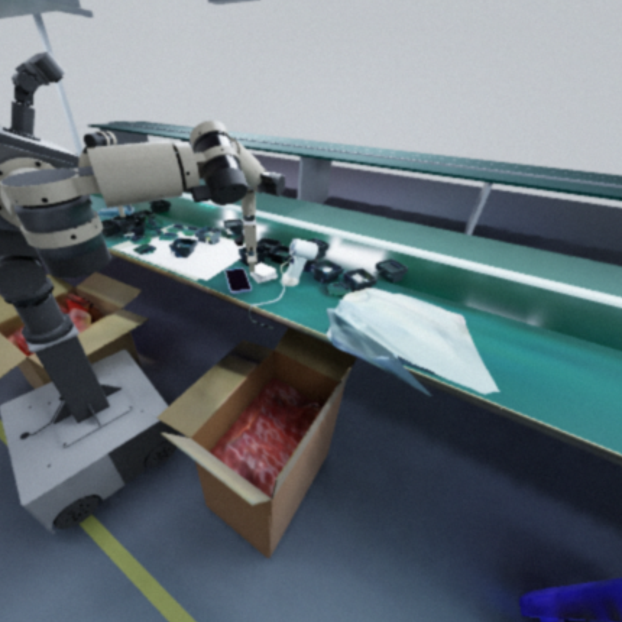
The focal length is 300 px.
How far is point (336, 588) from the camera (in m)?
1.028
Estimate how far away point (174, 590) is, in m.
1.010
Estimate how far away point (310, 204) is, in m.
1.949
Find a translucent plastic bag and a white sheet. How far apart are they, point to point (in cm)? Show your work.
Translucent plastic bag: pixel (427, 333), depth ≈ 82.9 cm
White sheet: pixel (207, 262), depth ≈ 125.5 cm
Offset in the image plane ≈ 75.0 cm
Depth offset = 125.5 - 82.9 = 42.6 cm
Total distance = √(offset in the image plane² + depth offset²) = √(75.0² + 42.6²) = 86.3 cm
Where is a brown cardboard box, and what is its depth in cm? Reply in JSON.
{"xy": [210, 421], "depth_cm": 100.7}
